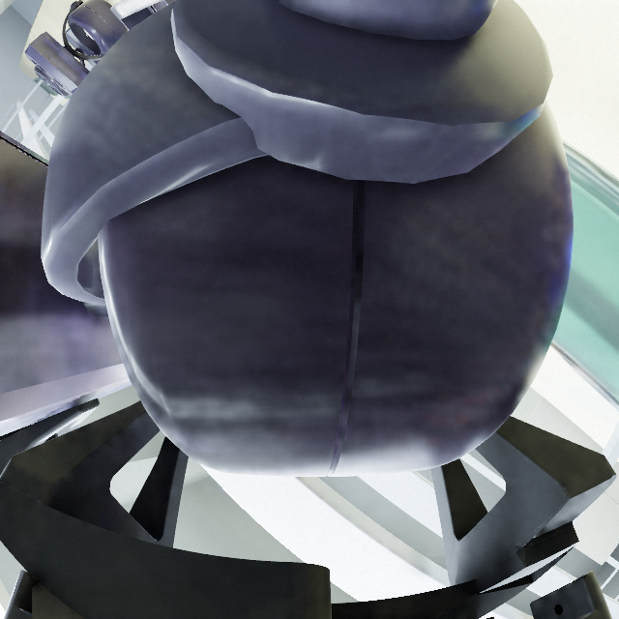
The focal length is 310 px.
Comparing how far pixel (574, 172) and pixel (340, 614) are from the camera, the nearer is pixel (340, 614).
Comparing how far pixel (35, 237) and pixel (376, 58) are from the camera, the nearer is pixel (376, 58).
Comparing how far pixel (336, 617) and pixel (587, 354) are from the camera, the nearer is pixel (336, 617).
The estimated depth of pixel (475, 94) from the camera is 1.5 cm.
